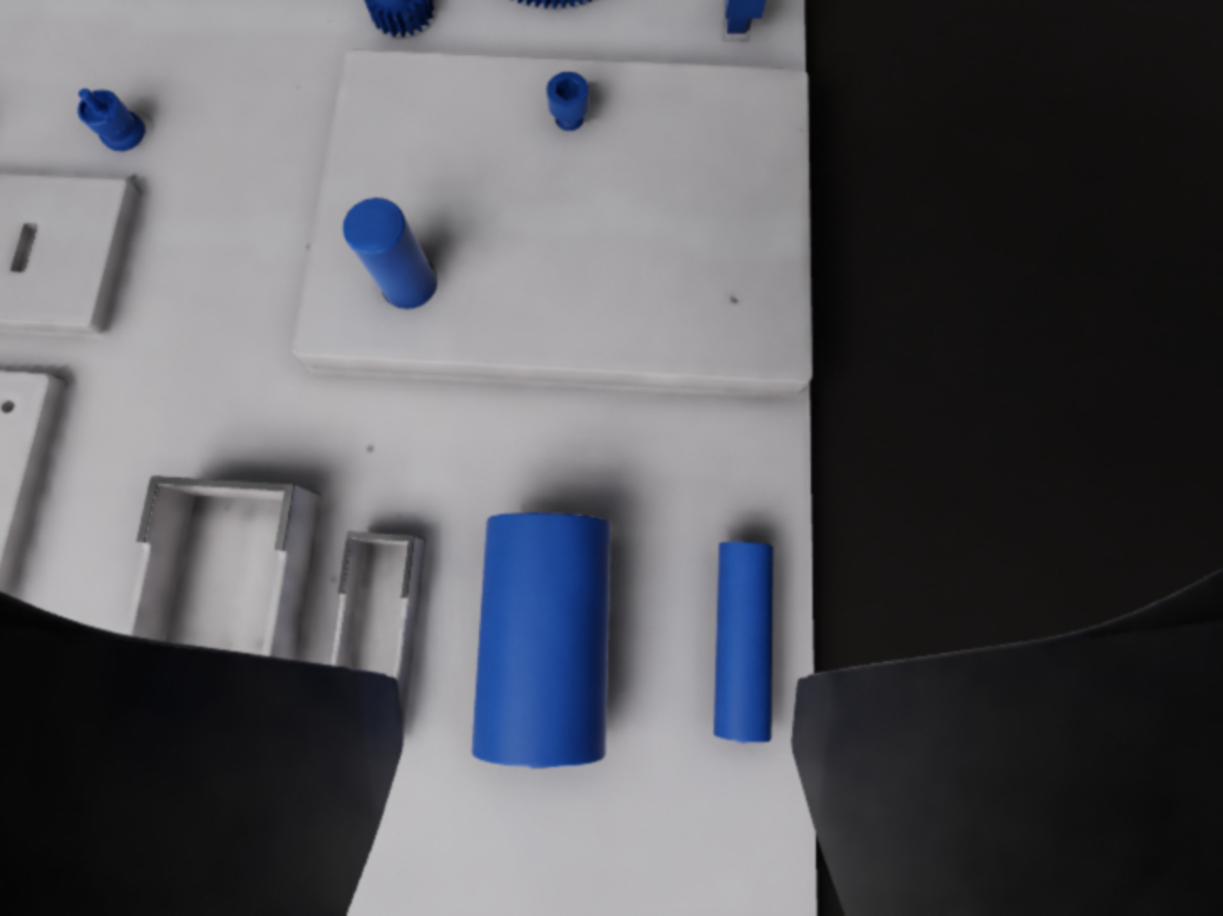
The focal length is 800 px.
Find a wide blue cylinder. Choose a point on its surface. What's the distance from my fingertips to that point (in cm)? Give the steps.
Where the fingertips would meet: at (597, 708), depth ≈ 10.7 cm
Wide blue cylinder: at (552, 632), depth ≈ 19.0 cm
Forward = object depth − fingertip depth = 19.0 − 10.7 = 8.3 cm
Right of the fingertips ≈ -1.1 cm
Down from the fingertips ≈ 1.6 cm
Straight-line distance = √(forward² + right² + down²) = √(8.3² + (-1.1)² + 1.6²) = 8.5 cm
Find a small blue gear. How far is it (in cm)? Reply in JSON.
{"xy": [404, 0], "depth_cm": 26.7}
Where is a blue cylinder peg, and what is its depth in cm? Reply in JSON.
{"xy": [409, 278], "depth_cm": 22.0}
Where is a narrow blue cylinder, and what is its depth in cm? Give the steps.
Location: (736, 570)
Edges: (742, 743), (744, 542)
Size in the image = √((744 − 742)² + (743 − 542)²) = 201 px
True size ≈ 4.9 cm
Distance from the camera = focal length × true size / size in the image = 800 × 4.9 / 201 = 19.5 cm
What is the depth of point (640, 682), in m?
0.218
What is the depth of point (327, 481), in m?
0.234
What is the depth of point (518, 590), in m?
0.194
